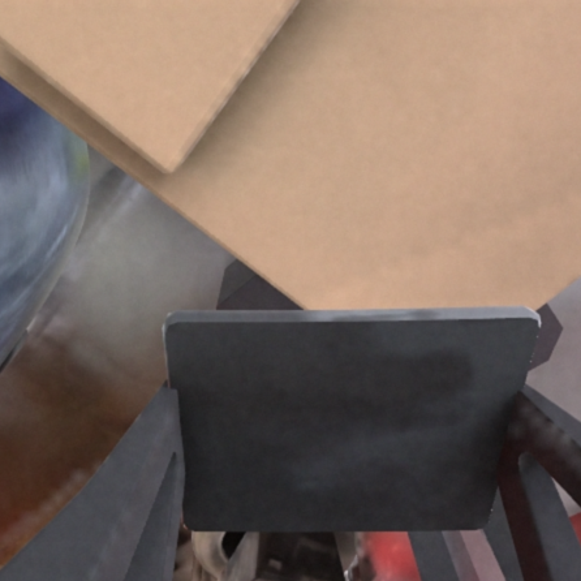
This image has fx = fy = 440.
The width across the black rectangular slab seen at (394, 388) works out to 7 cm.
The camera sees the black rectangular slab seen at (394, 388) at a depth of 9 cm.
